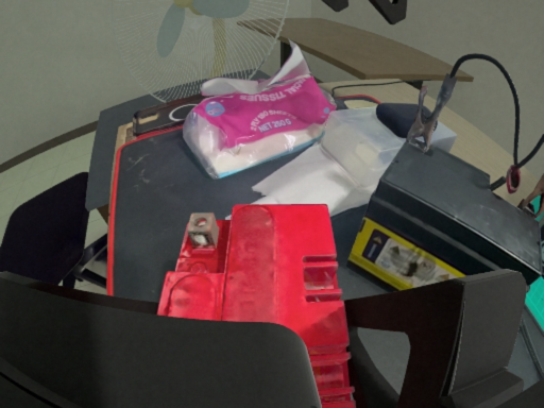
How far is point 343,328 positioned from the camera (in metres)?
0.08

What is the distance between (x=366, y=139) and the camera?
0.751 feet

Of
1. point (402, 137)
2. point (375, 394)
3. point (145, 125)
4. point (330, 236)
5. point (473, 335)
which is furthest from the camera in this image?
point (145, 125)

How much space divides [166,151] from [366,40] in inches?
52.82

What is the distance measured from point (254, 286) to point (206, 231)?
3.4 centimetres

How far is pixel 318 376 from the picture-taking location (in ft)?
0.25

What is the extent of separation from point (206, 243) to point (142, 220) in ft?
0.46

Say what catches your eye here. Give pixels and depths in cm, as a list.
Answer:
- electric fan (220, 6): 43.4 cm
- small black battery (444, 198): 11.8 cm
- pink tissue pack (259, 128): 27.4 cm

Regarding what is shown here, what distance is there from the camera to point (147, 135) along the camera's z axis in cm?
32.7

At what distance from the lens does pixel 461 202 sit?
4.54 inches

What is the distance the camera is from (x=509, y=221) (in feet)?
0.34

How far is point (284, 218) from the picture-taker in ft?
0.36

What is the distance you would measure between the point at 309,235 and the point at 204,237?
46 millimetres

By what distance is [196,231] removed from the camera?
10.8 cm

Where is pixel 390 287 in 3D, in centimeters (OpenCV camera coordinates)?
(8.3, 5.9, 16.6)

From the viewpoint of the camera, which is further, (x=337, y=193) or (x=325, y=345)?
(x=337, y=193)

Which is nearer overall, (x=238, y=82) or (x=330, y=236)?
(x=330, y=236)

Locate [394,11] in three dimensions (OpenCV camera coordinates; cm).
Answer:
(8.2, -12.9, 12.9)
